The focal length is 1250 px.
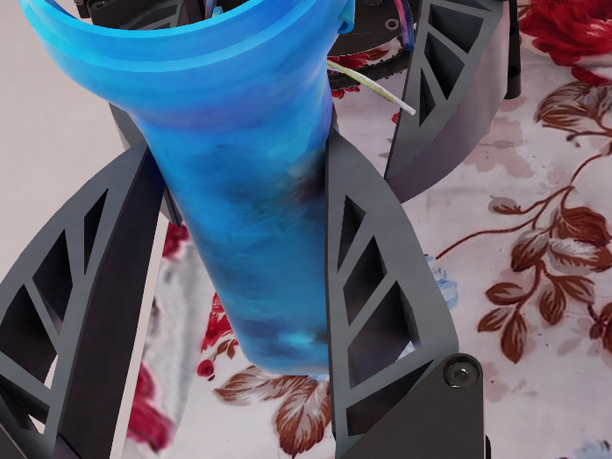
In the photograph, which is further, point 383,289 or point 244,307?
point 244,307

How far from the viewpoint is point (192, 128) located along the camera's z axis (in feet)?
0.740

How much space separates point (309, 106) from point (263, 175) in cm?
1.8

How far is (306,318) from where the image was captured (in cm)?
29.6

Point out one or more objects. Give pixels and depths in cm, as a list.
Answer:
- blue flashlight housing (205,120): 21.9 cm

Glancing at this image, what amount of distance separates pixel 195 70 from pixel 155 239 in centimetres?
141.0

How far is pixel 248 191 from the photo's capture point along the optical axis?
24.8 cm

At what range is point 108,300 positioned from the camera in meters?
0.238

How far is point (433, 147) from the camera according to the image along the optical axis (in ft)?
0.977

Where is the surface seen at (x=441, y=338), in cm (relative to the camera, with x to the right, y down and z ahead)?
(2.3, 1.9, 21.4)

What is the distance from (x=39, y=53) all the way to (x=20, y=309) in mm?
1713

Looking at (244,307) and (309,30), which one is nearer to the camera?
(309,30)

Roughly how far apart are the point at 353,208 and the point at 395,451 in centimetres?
5.7

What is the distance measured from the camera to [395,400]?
0.218m

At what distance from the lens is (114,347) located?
24.2cm

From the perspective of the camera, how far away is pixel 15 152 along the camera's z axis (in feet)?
5.743

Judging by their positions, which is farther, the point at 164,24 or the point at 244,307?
the point at 164,24

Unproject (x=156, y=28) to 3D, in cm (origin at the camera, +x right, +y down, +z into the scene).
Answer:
(-4.0, -5.4, 33.8)
